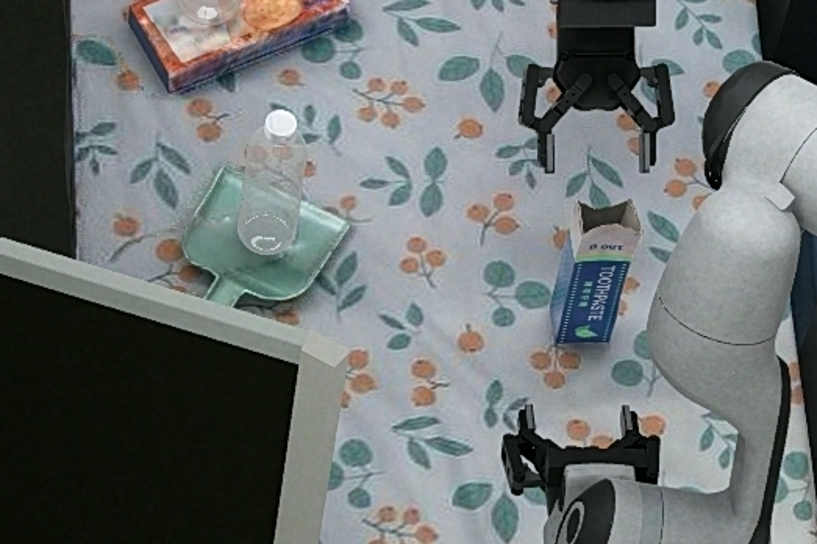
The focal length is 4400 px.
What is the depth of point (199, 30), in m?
4.388
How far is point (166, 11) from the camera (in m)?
4.393
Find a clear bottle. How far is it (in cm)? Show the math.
Location: (264, 221)
Opposite edges: (242, 187), (301, 195)
Span in the image = sqrt((301 - 242)^2 + (195 - 187)^2) = 60 px
Actual span ≈ 5.7 cm
Distance from the camera = focal length * actual span / span in the image = 4400 * 5.7 / 60 = 418.0 cm
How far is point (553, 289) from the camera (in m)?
4.296
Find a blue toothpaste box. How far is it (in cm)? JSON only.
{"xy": [602, 277], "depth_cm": 420.2}
